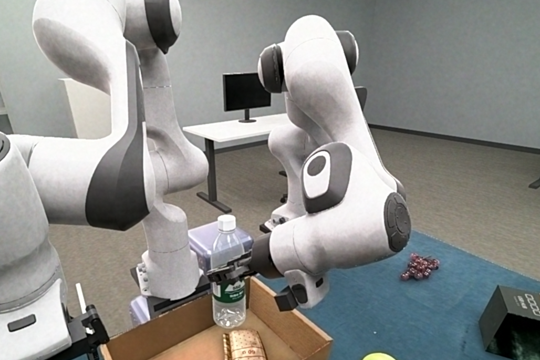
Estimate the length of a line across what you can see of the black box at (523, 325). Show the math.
Actual span ≈ 15.1 cm
Edges: (513, 359), (534, 292)
Span in pixels = √((534 - 513)² + (359 - 292)²) = 70 px
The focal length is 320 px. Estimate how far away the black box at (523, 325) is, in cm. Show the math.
Distance from the camera = focal length · actual span / span in pixels = 320 · 15.1 / 70 = 69.0 cm
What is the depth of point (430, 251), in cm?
107.9
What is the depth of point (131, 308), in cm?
141.5
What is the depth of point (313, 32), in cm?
56.3
